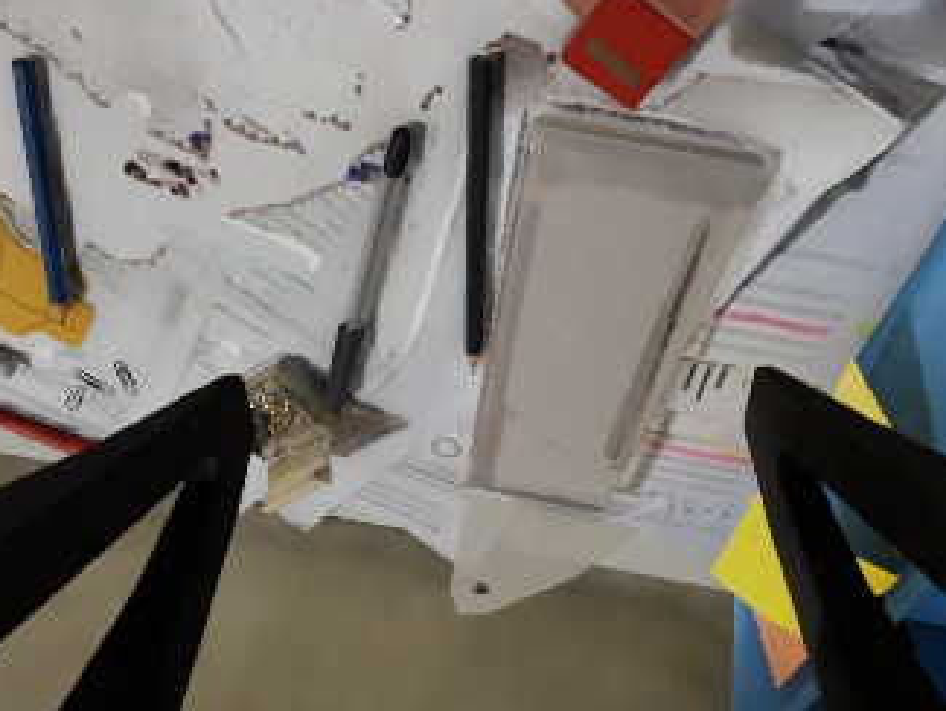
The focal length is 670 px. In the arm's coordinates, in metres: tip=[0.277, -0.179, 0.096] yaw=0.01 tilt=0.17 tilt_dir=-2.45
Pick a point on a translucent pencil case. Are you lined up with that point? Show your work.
Translucent pencil case: pixel (583, 389)
Where the gripper would land: (545, 136)
Gap right in the image ≈ 0.018 m
Gap up in the image ≈ -0.107 m
Image right, in the arm's axes = (cos(yaw), sin(yaw)) = (cos(0.01), sin(0.01)) = (1.000, 0.010)
Image up, in the arm's axes = (-sin(yaw), cos(yaw)) = (-0.010, 1.000)
Move = gap right × image right + gap up × image up = 0.018 × (1.000, 0.010) + (-0.107) × (-0.010, 1.000) = (0.019, -0.107) m
New position = tip + move = (0.277, -0.179) + (0.019, -0.107) = (0.296, -0.286) m
Distance to move = √(0.019² + (-0.107)²) = 0.109 m
Lined up (within 0.02 m)? 0.109 ≥ 0.02, so no
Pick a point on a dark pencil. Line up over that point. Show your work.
Dark pencil: pixel (475, 275)
Where the gripper would land: (545, 136)
Gap right in the image ≈ -0.026 m
Gap up in the image ≈ -0.062 m
Image right, in the arm's axes = (cos(yaw), sin(yaw)) = (cos(0.01), sin(0.01)) = (1.000, 0.010)
Image up, in the arm's axes = (-sin(yaw), cos(yaw)) = (-0.010, 1.000)
Move = gap right × image right + gap up × image up = -0.026 × (1.000, 0.010) + (-0.062) × (-0.010, 1.000) = (-0.025, -0.062) m
New position = tip + move = (0.277, -0.179) + (-0.025, -0.062) = (0.252, -0.241) m
Distance to move = √((-0.025)² + (-0.062)²) = 0.067 m
Lined up to begin with (within 0.02 m)? 0.067 ≥ 0.02, so no
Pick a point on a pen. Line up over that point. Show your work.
Pen: pixel (388, 179)
Where the gripper would land: (545, 136)
Gap right in the image ≈ -0.054 m
Gap up in the image ≈ -0.021 m
Image right, in the arm's axes = (cos(yaw), sin(yaw)) = (cos(0.01), sin(0.01)) = (1.000, 0.010)
Image up, in the arm's axes = (-sin(yaw), cos(yaw)) = (-0.010, 1.000)
Move = gap right × image right + gap up × image up = -0.054 × (1.000, 0.010) + (-0.021) × (-0.010, 1.000) = (-0.054, -0.022) m
New position = tip + move = (0.277, -0.179) + (-0.054, -0.022) = (0.223, -0.201) m
Distance to move = √((-0.054)² + (-0.022)²) = 0.058 m
Lined up to begin with (within 0.02 m)? 0.058 ≥ 0.02, so no
